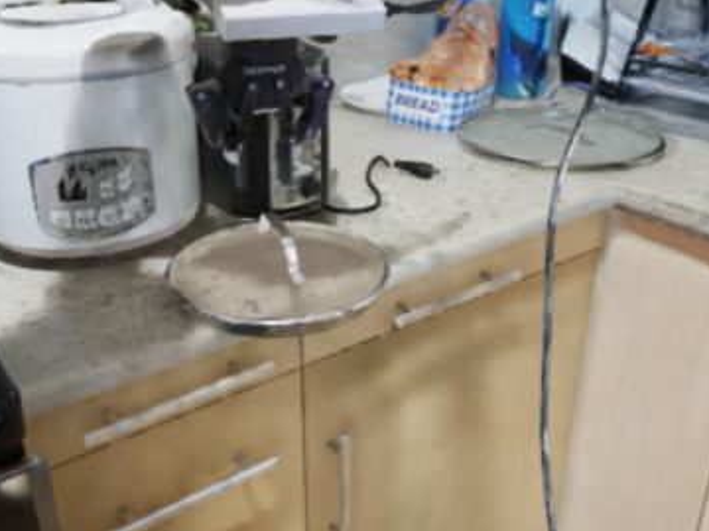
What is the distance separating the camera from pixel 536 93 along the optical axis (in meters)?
1.453

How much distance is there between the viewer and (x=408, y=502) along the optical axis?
1.077 m

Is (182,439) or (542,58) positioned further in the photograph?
(542,58)

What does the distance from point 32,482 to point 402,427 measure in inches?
21.49

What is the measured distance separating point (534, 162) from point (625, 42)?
522 millimetres

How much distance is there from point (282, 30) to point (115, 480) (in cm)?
46.4

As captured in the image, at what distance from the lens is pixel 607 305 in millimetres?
1161

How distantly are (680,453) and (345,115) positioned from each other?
75.3cm

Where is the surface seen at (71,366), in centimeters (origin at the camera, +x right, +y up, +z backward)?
(-24.5, -8.6, -65.2)

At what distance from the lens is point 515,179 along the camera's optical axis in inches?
42.23

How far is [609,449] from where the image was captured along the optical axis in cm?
123.5

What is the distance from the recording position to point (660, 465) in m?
1.165

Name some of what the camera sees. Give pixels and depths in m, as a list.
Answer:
- glass pot lid (268, 262): 0.758 m
- white appliance (93, 97): 0.729 m

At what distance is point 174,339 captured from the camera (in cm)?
69.8

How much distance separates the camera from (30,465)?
1.780 feet

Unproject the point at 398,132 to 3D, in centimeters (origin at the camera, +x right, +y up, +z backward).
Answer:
(6.7, 22.0, -127.4)
